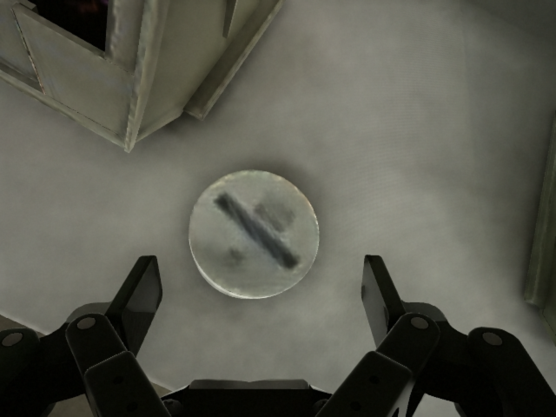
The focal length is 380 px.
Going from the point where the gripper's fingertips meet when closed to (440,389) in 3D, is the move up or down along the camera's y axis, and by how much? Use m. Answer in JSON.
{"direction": "down", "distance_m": 0.030}

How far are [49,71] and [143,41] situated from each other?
0.205 ft

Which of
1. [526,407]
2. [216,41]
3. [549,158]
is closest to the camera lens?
[526,407]

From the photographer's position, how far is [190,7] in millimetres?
161

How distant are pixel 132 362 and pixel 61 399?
37mm

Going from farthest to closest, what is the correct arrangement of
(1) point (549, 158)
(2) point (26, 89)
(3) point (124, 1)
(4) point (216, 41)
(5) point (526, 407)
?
(1) point (549, 158), (4) point (216, 41), (2) point (26, 89), (3) point (124, 1), (5) point (526, 407)

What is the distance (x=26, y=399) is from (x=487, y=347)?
0.421 feet

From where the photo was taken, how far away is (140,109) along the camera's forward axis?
0.462 ft

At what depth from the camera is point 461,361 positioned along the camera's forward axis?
105 millimetres

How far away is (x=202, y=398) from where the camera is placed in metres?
0.09

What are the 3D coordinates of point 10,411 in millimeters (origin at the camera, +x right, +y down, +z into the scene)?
(-78, 59, 111)

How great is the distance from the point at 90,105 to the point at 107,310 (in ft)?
0.28

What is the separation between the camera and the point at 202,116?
22.2 centimetres

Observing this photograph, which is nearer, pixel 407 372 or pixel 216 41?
pixel 407 372

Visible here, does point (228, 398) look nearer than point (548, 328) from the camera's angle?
Yes

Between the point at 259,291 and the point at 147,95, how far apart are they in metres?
0.10

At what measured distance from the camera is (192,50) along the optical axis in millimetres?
189

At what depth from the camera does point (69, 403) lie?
3.415 feet

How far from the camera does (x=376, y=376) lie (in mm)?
90

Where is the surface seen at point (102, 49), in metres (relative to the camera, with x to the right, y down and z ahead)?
(-0.075, -0.069, 0.164)

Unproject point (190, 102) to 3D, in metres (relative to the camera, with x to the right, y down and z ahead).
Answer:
(-0.052, -0.063, 0.225)

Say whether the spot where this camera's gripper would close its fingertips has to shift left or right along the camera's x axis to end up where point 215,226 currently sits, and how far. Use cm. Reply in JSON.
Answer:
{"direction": "left", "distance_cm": 2.2}

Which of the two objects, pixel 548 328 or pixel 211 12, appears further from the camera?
pixel 548 328

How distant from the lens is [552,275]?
0.796 ft

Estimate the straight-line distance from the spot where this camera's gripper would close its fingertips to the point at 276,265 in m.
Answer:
0.01

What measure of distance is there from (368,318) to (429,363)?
0.04m

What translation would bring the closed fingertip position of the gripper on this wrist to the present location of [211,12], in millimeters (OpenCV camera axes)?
(-25, -118, 18)
